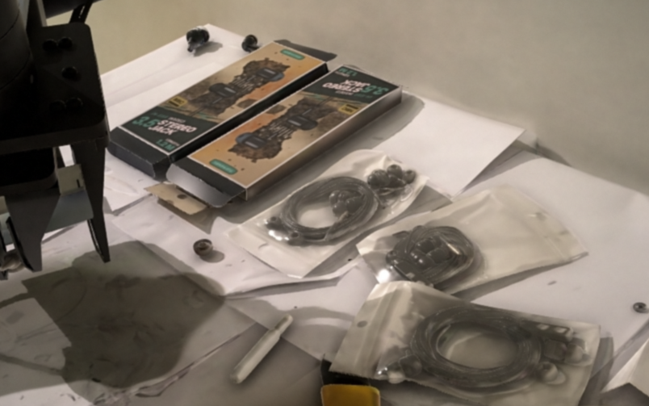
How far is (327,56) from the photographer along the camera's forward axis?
86.4cm

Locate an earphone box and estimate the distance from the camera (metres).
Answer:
[296,140], 0.758 metres

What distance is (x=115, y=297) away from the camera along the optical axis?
64.4 centimetres

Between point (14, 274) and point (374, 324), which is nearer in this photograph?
point (374, 324)

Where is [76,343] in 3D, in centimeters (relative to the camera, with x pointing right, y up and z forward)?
(-15.7, -8.9, 60.9)

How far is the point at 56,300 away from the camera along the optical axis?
0.646 metres

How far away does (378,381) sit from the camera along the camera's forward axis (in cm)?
55.9

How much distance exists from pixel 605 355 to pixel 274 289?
0.212m

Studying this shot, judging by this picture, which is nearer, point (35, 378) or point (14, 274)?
point (35, 378)

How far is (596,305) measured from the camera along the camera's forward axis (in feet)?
1.965

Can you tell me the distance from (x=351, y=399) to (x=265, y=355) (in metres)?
0.078

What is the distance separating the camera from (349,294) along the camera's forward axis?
62.7 centimetres

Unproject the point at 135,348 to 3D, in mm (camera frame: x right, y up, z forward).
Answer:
(-118, -91, 601)

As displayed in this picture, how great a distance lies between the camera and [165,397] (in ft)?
1.850

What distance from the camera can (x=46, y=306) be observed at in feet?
2.105

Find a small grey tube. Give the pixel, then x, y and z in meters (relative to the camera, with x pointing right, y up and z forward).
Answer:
(241, 367), at (-0.049, -0.097, 0.565)

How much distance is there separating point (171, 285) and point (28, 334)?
9.7 cm

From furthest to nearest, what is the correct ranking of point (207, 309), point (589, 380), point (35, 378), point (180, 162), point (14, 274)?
point (180, 162)
point (14, 274)
point (207, 309)
point (35, 378)
point (589, 380)

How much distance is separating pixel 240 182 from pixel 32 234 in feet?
1.086
